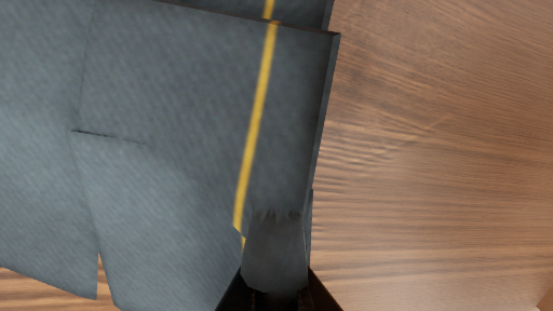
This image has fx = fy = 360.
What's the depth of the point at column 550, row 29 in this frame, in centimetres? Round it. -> 25 cm, roughly.
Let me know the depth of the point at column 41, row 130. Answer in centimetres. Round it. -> It's about 12 cm away.
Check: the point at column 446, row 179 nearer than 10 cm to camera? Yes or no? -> No
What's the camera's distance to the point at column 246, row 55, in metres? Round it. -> About 0.09 m from the camera.
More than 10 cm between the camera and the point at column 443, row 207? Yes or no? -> Yes
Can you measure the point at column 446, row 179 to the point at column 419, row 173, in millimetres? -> Estimated: 32 mm.
